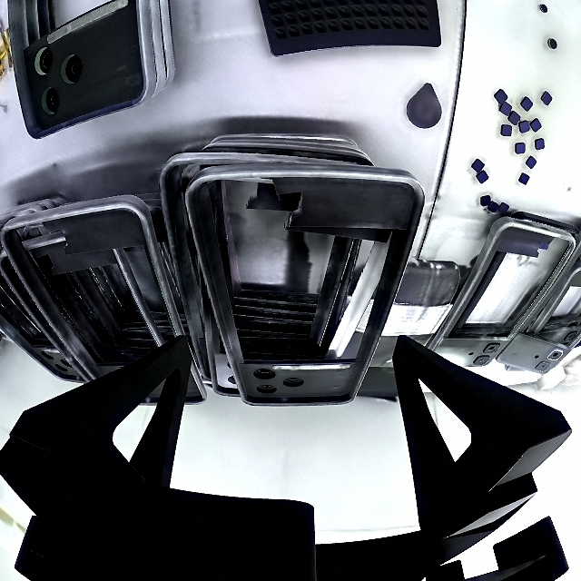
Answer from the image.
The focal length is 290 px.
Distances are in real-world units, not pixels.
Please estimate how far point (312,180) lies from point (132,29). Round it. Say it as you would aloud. ten centimetres
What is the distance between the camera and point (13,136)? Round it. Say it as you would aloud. thirteen centimetres
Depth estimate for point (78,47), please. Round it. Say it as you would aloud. seven centimetres
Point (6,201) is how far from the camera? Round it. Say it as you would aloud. seventeen centimetres
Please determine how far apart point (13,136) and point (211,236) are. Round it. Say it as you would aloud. twenty-one centimetres
